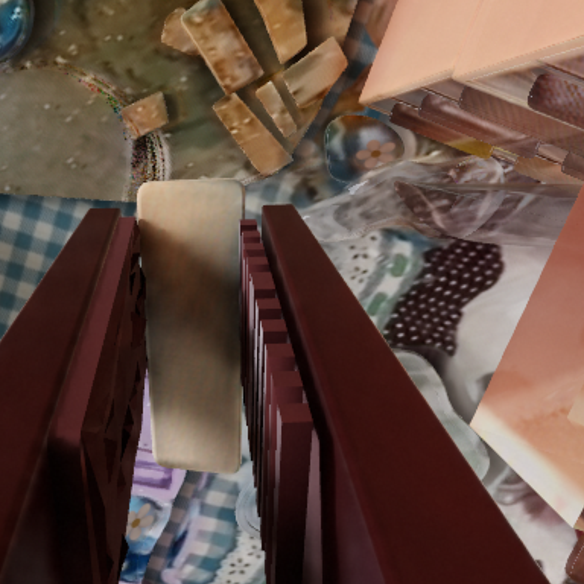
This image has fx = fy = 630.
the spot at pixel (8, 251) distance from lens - 11.5 in
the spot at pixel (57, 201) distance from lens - 11.5 in
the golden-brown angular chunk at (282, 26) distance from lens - 11.0 in
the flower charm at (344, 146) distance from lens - 11.8 in
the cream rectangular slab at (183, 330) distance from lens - 3.1 in
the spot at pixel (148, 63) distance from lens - 11.0 in
